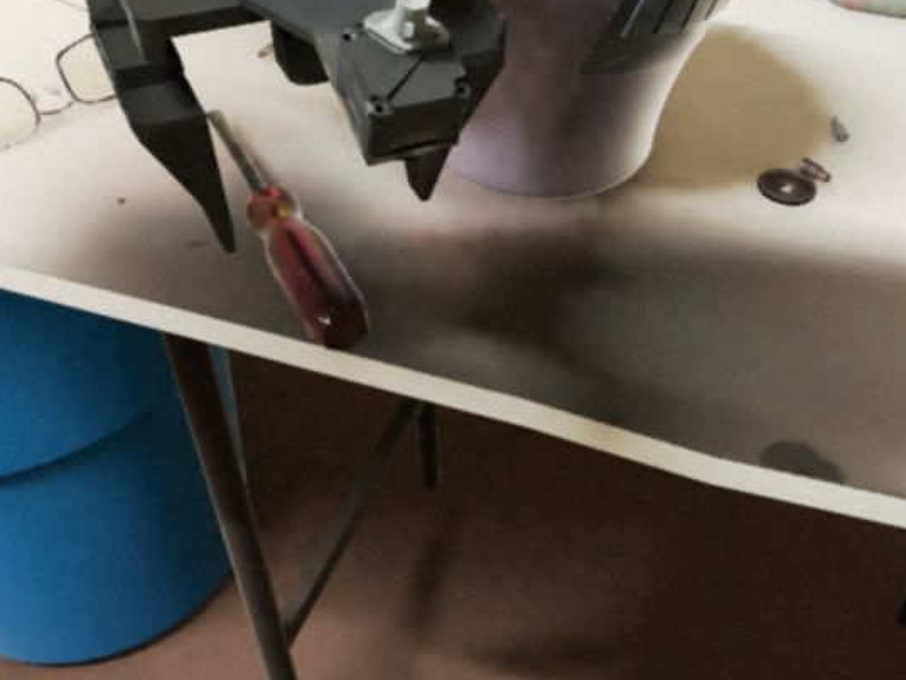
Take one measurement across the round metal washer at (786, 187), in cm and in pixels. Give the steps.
True size: about 3.1 cm
Edge pixels: (757, 187), (816, 187)
Size in the image = 816 - 757 = 59 px
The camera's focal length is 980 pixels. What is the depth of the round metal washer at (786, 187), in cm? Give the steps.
Distance from the camera = focal length * true size / size in the image = 980 * 3.1 / 59 = 51.5 cm
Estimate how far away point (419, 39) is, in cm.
23.3
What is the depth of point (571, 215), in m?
0.482
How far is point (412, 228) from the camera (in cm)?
46.7
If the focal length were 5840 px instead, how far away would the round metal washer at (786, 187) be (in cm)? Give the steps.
Distance from the camera = focal length * true size / size in the image = 5840 * 3.1 / 59 = 306.8 cm
